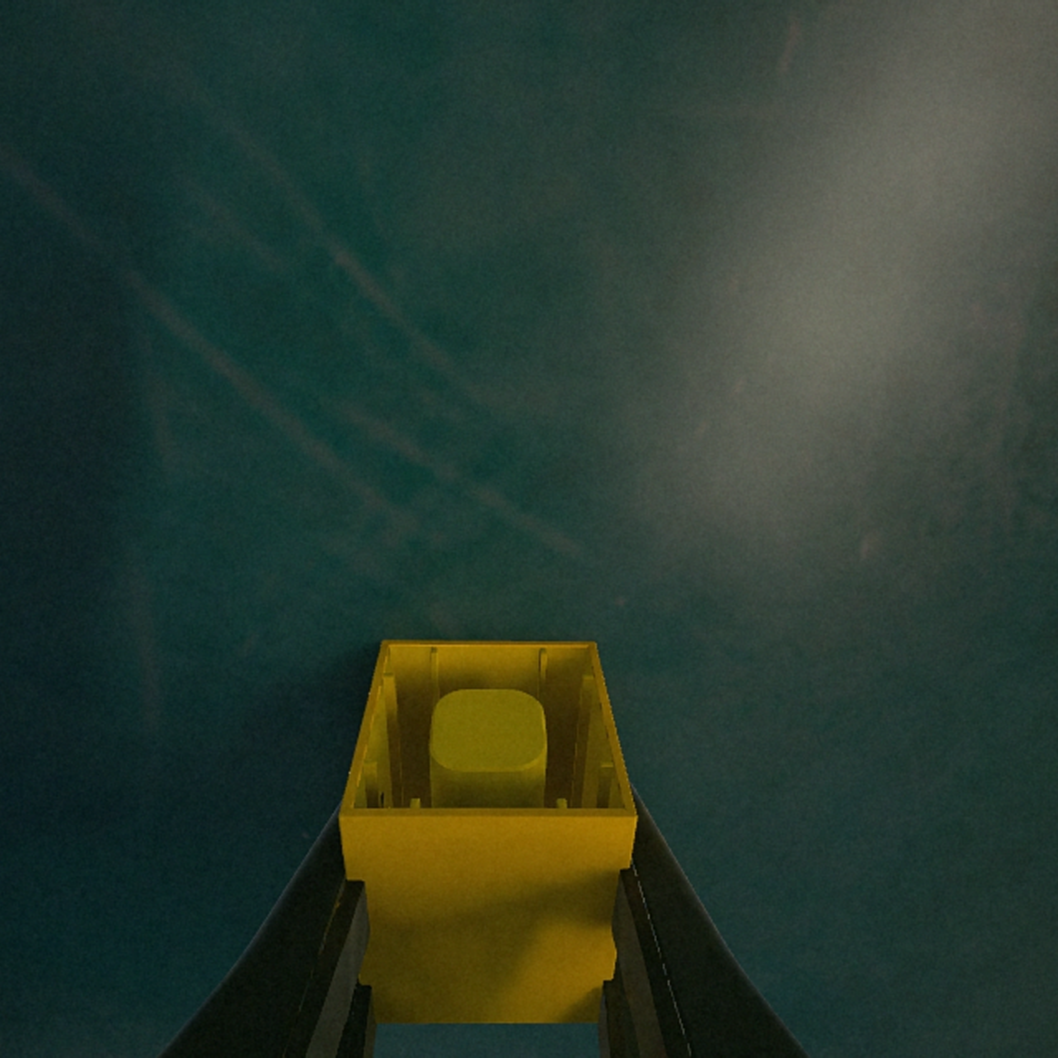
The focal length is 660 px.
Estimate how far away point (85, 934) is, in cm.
12.8
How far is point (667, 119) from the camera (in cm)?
6.9
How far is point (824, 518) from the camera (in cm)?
9.1
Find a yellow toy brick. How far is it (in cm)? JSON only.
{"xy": [462, 756], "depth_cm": 8.0}
